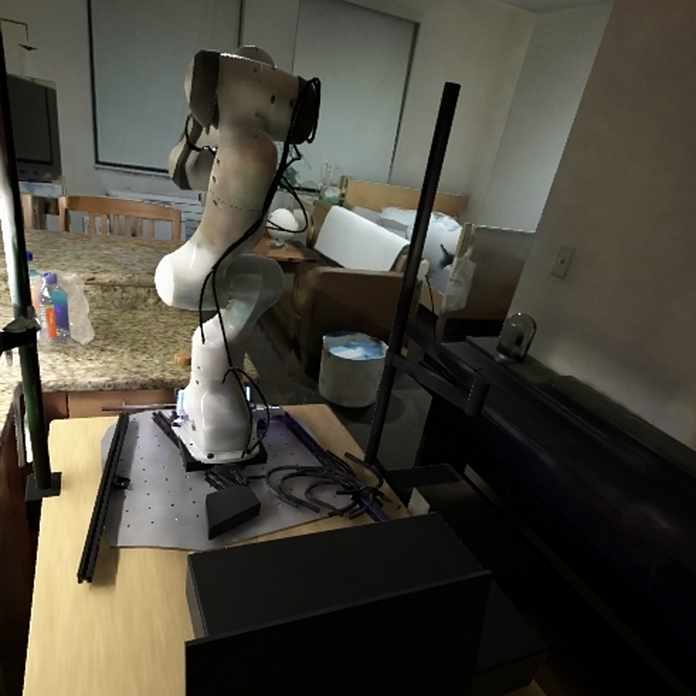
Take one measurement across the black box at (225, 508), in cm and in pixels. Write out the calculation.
Physical span ≈ 10.8 cm
Edges: (205, 519), (254, 494)
Span in the image = √((254 − 205)² + (519 − 494)²) = 55 px
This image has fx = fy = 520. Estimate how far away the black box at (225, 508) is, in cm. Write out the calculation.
Depth = focal length × physical span / span in the image = 520 × 10.8 / 55 = 102.1 cm
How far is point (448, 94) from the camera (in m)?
0.880
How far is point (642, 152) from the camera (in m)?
1.759
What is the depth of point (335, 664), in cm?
55.8
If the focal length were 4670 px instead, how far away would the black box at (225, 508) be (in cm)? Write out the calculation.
Depth = focal length × physical span / span in the image = 4670 × 10.8 / 55 = 917.0 cm
